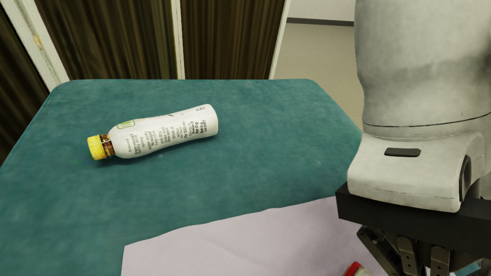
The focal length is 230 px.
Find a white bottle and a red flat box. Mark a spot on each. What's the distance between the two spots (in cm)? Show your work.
White bottle: pixel (145, 129), depth ≈ 38.8 cm
Red flat box: pixel (347, 272), depth ≈ 26.2 cm
Offset in the image plane ≈ 33.6 cm
Depth offset = 38.8 − 26.2 = 12.6 cm
Distance = √(offset in the image plane² + depth offset²) = √(33.6² + 12.6²) = 35.9 cm
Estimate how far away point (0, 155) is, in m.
0.62
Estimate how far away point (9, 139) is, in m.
0.61
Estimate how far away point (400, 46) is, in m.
0.16
